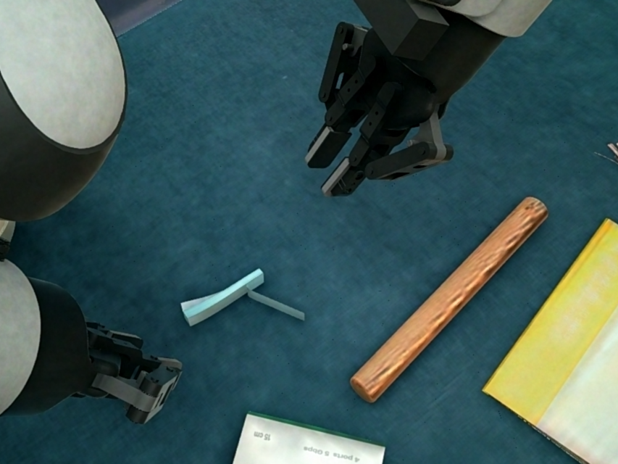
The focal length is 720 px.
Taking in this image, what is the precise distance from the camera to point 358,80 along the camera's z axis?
498 millimetres

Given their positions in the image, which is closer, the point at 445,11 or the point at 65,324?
the point at 65,324

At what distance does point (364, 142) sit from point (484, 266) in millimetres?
188

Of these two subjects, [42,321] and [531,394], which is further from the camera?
[531,394]

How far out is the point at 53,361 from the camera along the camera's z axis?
36.3 centimetres

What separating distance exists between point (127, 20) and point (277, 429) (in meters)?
0.655

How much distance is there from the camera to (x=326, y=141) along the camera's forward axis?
21.09 inches

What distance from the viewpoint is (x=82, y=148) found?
9.76 inches

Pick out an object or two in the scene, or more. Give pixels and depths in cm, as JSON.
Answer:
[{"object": "brown wooden stick", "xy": [444, 312], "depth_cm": 60.2}, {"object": "light blue bent strip", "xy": [263, 298], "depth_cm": 61.6}]

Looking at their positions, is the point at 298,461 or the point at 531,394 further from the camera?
the point at 531,394

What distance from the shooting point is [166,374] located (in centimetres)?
44.2

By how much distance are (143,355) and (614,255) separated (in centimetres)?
42.9

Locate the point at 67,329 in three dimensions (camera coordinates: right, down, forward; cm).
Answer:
(-12.6, 5.1, 37.5)

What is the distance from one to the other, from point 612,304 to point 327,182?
0.933 feet

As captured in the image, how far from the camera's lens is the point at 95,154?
255mm

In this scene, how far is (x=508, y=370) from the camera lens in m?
0.601

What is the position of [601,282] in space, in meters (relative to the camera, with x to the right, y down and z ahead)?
(0.258, 0.044, 0.639)

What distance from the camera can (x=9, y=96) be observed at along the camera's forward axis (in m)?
0.220
